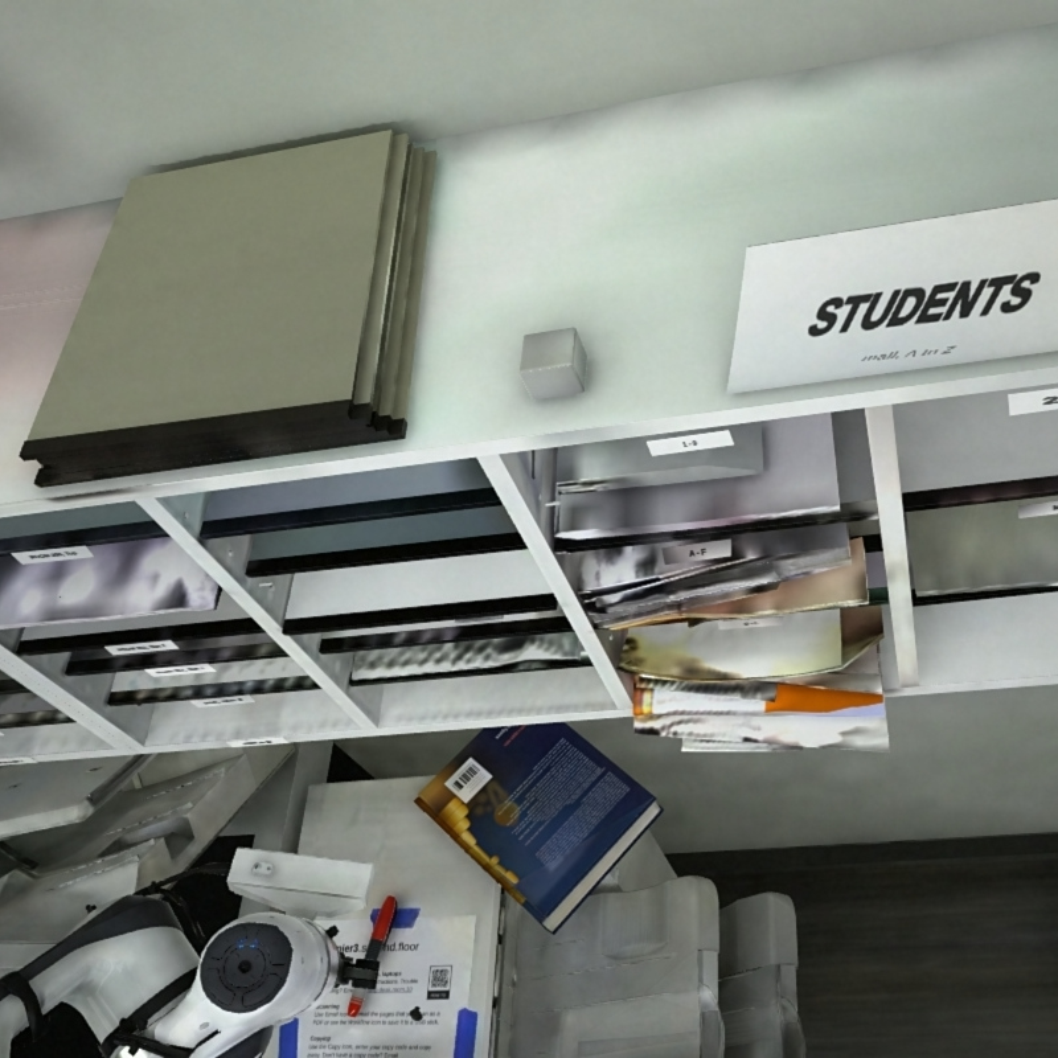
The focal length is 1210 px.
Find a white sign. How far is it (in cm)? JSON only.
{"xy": [800, 288], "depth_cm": 68.8}
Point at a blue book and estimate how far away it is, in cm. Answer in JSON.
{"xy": [536, 844], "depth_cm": 141.0}
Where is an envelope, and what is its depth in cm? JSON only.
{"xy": [786, 594], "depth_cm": 89.5}
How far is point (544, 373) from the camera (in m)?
0.741
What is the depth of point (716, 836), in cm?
225.3
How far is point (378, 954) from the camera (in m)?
1.417
